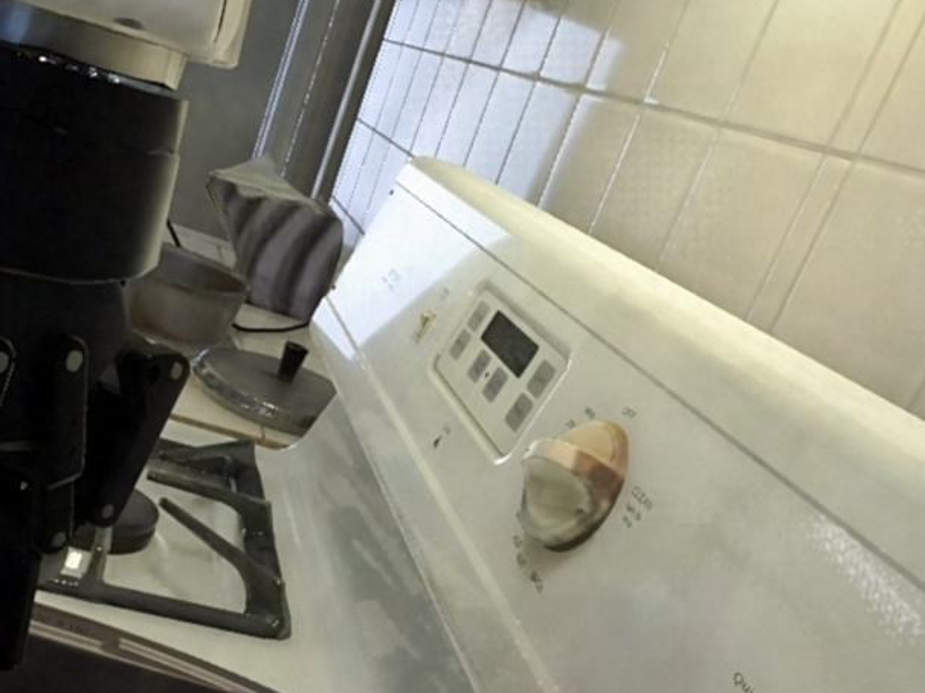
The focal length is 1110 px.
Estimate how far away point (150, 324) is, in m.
1.019
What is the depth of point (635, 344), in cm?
42.3
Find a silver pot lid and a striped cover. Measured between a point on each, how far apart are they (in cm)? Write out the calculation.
Silver pot lid: at (228, 371), depth: about 95.2 cm
Striped cover: at (295, 232), depth: about 127.7 cm
Gap across the image: about 20.0 cm
Depth gap = 127.7 - 95.2 = 32.5 cm
Total distance = sqrt(gap across the image^2 + depth gap^2) = sqrt(20.0^2 + 32.5^2) = 38.2 cm
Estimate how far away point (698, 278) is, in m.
0.598
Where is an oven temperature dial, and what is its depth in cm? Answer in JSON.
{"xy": [594, 457], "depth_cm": 38.8}
